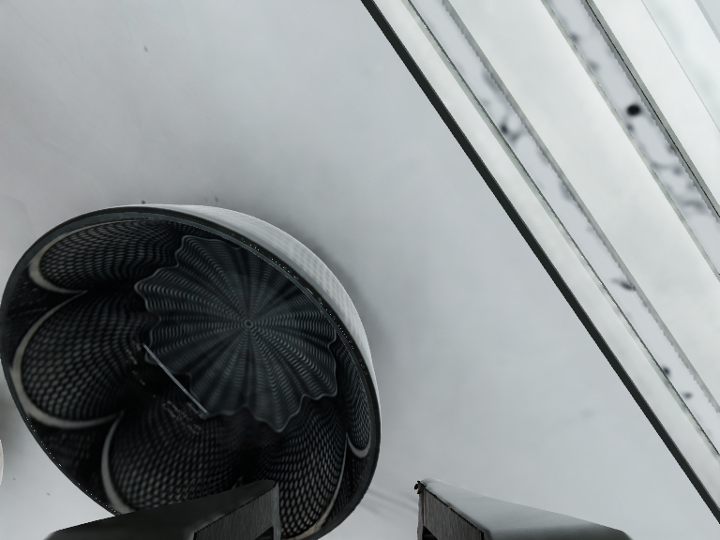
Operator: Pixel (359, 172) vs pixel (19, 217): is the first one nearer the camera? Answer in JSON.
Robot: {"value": true}
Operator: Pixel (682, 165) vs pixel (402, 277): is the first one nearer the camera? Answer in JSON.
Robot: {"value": true}
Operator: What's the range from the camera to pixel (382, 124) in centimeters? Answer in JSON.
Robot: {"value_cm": 18.7}
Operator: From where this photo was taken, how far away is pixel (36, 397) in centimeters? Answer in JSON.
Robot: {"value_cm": 19.2}
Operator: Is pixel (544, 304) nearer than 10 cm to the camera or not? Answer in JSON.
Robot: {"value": false}
